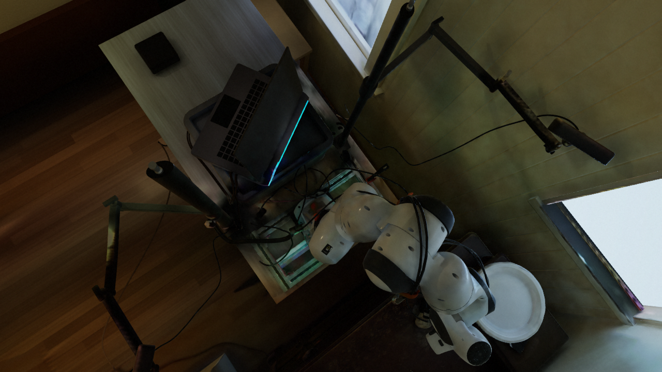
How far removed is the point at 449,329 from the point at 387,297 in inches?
19.64

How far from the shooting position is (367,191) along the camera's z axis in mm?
1078

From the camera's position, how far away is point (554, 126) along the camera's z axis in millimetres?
938

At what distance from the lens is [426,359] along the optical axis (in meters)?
1.406

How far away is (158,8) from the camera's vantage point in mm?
2026

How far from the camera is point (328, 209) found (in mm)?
1332

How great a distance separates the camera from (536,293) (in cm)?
133.6

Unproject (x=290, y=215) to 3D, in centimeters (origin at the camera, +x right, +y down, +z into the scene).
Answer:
(-14.8, 10.8, 142.0)

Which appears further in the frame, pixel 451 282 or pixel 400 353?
pixel 400 353

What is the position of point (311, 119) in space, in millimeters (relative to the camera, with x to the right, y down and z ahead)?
(-70, -235, 1369)

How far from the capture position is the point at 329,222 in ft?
3.479

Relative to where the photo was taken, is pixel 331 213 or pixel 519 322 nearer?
pixel 331 213

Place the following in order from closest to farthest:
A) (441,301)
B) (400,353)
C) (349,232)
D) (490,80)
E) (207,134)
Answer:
(441,301) → (349,232) → (490,80) → (207,134) → (400,353)

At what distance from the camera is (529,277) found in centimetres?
134.0

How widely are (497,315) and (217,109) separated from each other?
45.89 inches

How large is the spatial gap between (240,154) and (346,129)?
16.89 inches

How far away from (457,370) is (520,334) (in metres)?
0.271
